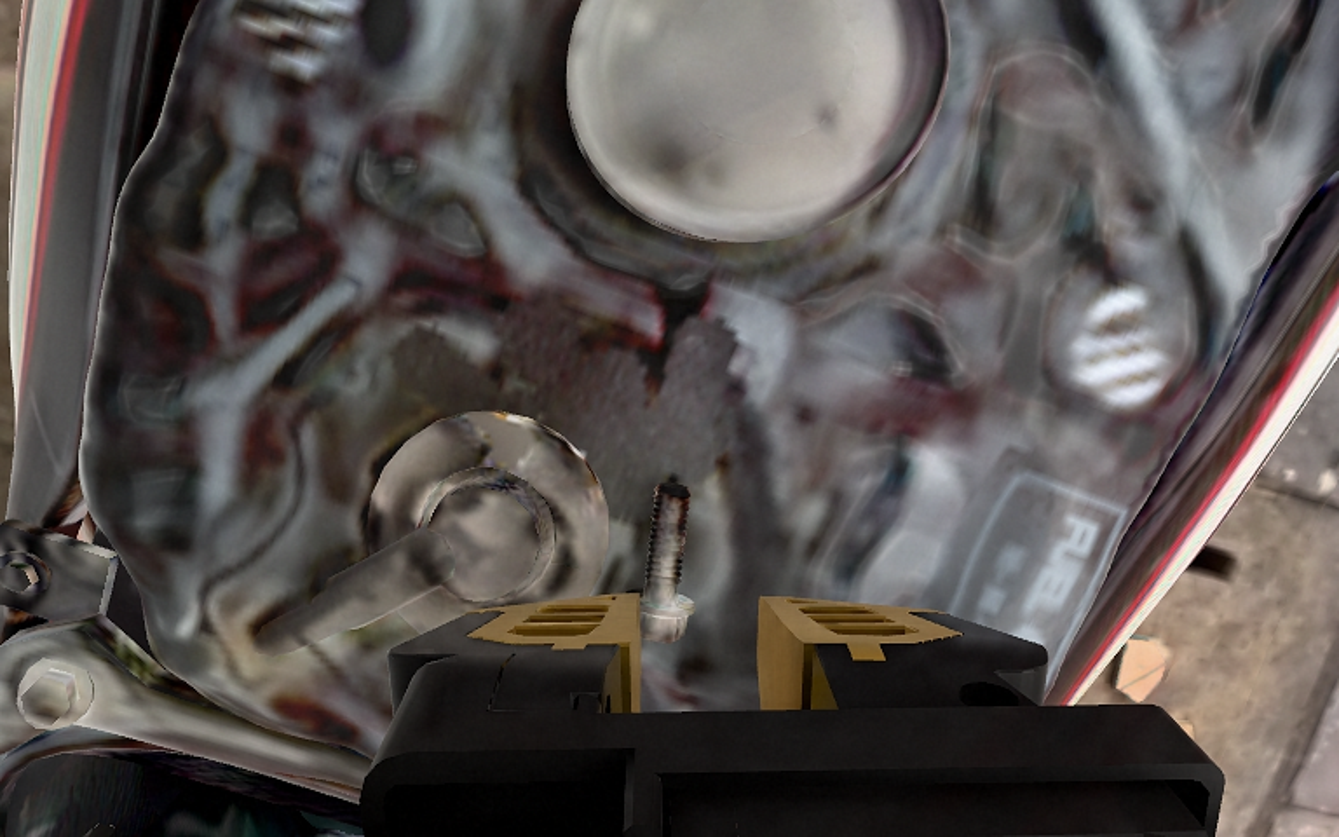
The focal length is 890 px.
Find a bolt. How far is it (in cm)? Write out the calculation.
Pixel: (665, 625)
Edges: (657, 486), (662, 641)
Span in pixels = sqrt((662 - 657)^2 + (641 - 486)^2) = 155 px
Real span: about 2.9 cm
Depth = focal length * real span / span in pixels = 890 * 2.9 / 155 = 16.7 cm
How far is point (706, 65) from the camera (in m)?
0.136
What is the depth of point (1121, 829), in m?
0.067
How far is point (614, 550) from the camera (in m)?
0.179
